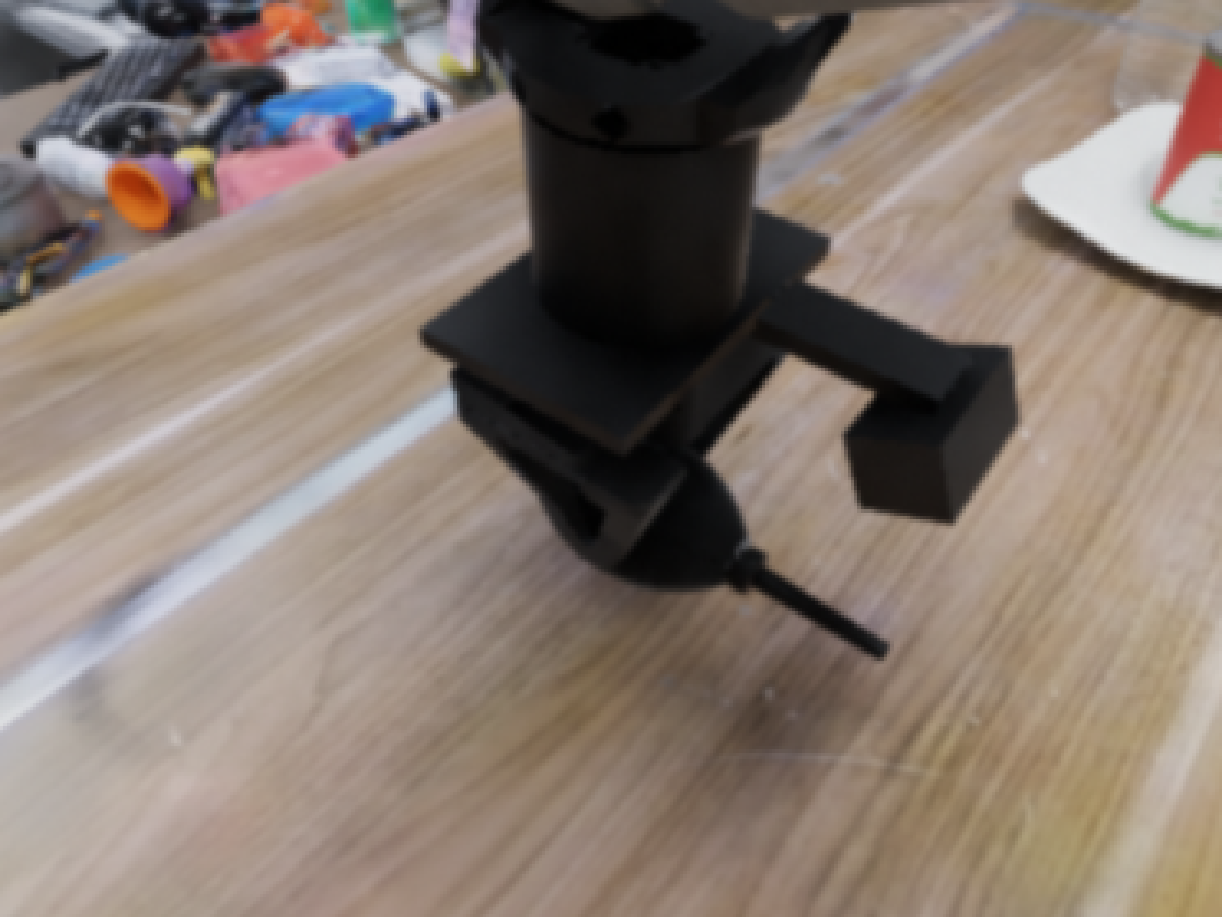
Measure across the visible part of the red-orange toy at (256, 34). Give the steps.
Actual span ≈ 14.2 cm
Endpoints: (210, 49), (315, 16)
Span in the image = √((315 - 210)² + (49 - 16)²) = 110 px
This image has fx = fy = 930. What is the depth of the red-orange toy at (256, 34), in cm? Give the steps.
Distance = focal length × actual span / span in the image = 930 × 14.2 / 110 = 120.1 cm
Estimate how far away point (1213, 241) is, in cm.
56.1
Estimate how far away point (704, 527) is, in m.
0.30
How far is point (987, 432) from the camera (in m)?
0.22
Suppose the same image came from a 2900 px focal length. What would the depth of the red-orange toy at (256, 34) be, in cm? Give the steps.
Distance = focal length × actual span / span in the image = 2900 × 14.2 / 110 = 374.4 cm
